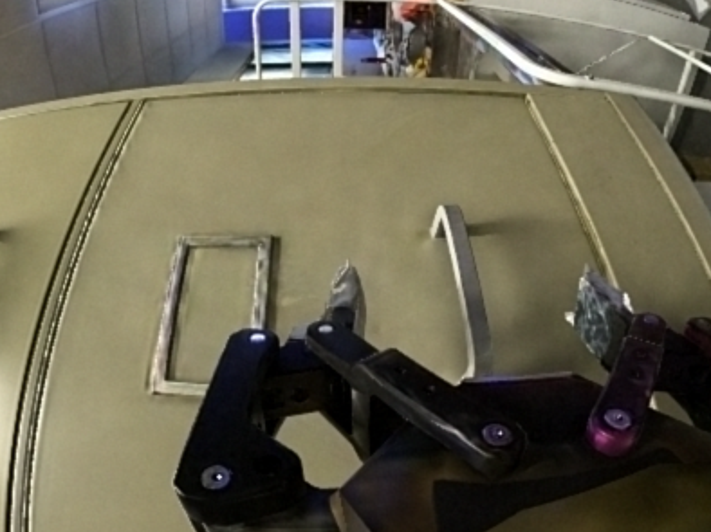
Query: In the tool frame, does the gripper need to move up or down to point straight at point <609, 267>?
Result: Down
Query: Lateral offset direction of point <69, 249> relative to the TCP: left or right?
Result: left
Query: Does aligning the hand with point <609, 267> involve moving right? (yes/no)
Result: Yes
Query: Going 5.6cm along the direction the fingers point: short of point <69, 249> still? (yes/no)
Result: No
